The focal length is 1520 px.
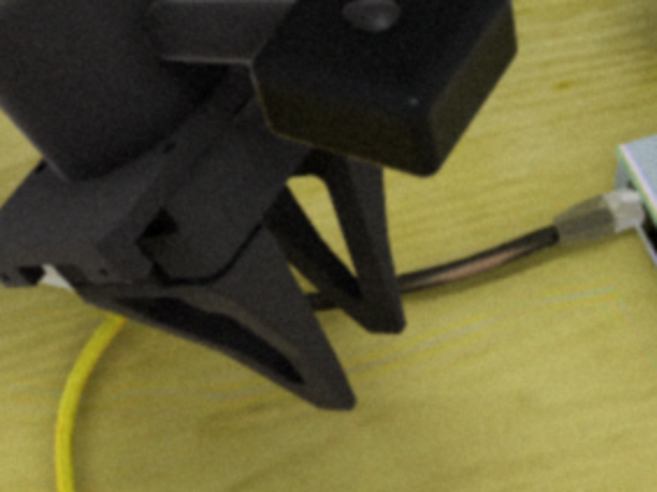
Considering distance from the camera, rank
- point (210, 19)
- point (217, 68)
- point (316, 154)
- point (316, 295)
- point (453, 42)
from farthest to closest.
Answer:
point (316, 295)
point (316, 154)
point (217, 68)
point (210, 19)
point (453, 42)

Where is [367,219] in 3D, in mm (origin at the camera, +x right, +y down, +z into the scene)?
(10, -7, 403)

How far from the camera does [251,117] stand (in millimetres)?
369

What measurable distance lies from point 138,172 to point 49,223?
0.088 feet

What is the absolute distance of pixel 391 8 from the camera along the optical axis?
0.311 metres

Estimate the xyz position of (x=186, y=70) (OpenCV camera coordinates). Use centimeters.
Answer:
(-3.3, -4.1, 35.9)

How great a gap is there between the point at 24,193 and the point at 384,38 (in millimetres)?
125

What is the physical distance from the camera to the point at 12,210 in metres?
0.386

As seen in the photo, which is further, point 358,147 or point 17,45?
point 17,45

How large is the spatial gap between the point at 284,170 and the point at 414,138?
0.076m

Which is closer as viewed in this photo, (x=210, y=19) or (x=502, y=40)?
(x=502, y=40)

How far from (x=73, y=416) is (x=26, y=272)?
124 mm

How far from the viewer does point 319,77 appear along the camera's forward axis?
30.5 centimetres

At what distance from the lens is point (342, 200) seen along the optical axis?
1.315 ft

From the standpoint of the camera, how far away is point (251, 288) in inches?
14.36

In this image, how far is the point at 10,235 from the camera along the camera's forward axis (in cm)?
37.4

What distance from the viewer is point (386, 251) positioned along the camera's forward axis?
0.415m
